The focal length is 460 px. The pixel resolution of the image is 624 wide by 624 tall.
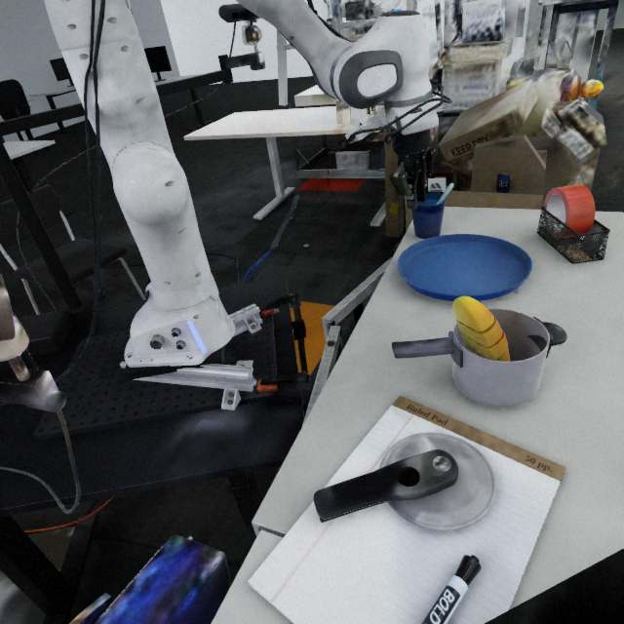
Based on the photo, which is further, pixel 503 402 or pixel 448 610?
pixel 503 402

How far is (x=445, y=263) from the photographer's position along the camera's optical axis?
93.6cm

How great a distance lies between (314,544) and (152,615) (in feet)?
0.63

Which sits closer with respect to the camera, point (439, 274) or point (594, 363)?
point (594, 363)

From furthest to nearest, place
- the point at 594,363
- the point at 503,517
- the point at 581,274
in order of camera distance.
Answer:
the point at 581,274
the point at 594,363
the point at 503,517

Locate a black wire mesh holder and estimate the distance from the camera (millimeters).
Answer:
(594, 259), 876 millimeters

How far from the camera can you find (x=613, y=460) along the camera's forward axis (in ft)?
1.74

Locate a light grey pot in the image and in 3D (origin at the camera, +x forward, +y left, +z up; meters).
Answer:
(500, 389), at (0.592, -0.243, -0.100)

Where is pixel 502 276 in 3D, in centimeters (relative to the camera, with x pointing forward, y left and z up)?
(86.9, -36.0, 6.7)

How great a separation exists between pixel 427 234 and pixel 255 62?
628 mm

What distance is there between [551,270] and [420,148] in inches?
13.35

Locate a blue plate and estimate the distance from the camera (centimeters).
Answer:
(428, 276), 90.5 centimeters

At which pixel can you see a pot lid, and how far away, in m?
(444, 488), 0.504 m

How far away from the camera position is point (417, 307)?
830 millimetres

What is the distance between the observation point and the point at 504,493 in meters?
0.51

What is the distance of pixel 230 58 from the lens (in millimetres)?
1184

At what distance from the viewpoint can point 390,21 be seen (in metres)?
0.74

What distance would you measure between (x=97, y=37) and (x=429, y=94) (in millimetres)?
540

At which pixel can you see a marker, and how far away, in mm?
(448, 604), 412 mm

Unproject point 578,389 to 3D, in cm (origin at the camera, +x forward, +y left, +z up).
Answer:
(62.5, -36.2, -10.5)

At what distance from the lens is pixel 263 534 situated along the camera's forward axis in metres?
0.51

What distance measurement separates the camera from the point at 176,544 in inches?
21.93
